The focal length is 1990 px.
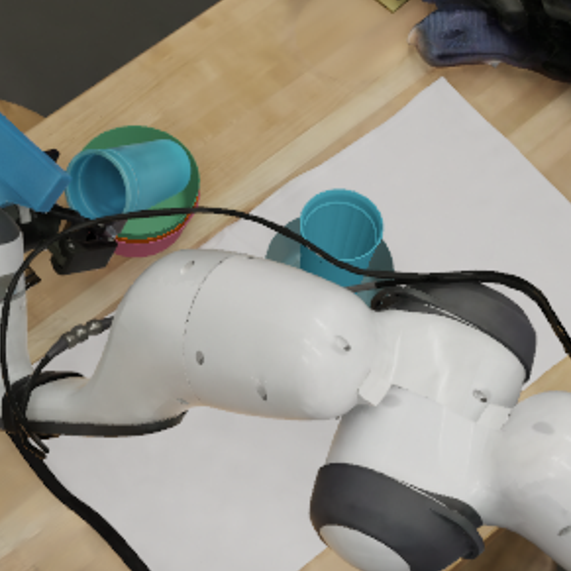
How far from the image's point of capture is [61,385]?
1.487 metres

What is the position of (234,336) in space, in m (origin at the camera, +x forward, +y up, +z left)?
(1.328, -0.034, 0.034)

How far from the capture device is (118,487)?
177.5 centimetres

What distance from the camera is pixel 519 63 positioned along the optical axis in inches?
79.59

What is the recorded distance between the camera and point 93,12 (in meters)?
3.298

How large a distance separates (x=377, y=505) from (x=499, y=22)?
81.1cm

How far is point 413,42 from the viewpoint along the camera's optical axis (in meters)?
2.037

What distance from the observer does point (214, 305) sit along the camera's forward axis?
4.400 ft

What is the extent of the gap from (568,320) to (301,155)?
30.8cm

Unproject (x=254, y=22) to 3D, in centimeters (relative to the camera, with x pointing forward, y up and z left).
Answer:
(204.7, 27.0, 3.2)

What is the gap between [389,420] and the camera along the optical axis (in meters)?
1.335

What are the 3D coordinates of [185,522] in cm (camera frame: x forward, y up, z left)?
(176.3, -21.0, 8.9)

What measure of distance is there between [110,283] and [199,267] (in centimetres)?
52.3

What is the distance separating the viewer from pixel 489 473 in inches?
52.06

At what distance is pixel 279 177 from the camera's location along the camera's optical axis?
1956 millimetres
